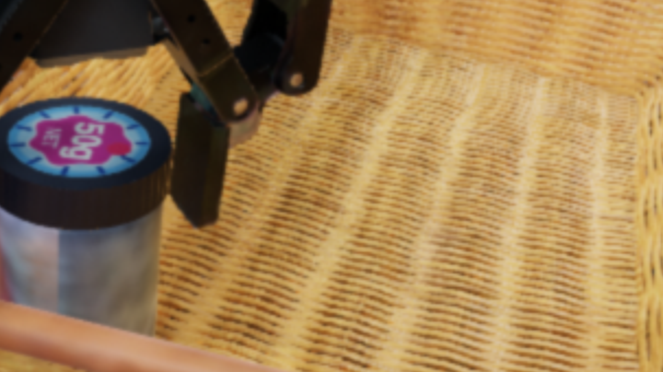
1. How far into the scene is the spot at pixel (14, 364), counting from the camera?
29.3 cm
2. Please tell me the depth of the spot at pixel (390, 296) as seen from the camera.
42.0 cm
3. What distance separates the spot at pixel (419, 314) from the camera?
40.8 cm
4. Give me the depth of the spot at pixel (176, 279).
40.1 cm
5. How far does the camera sit from the spot at pixel (252, 233)?
43.7 cm
6. Do you think the spot at pixel (3, 36) or the spot at pixel (513, 132) is closer to the camera?
the spot at pixel (3, 36)
7. The spot at pixel (14, 364) and the spot at pixel (419, 314): distance?
16.1 cm
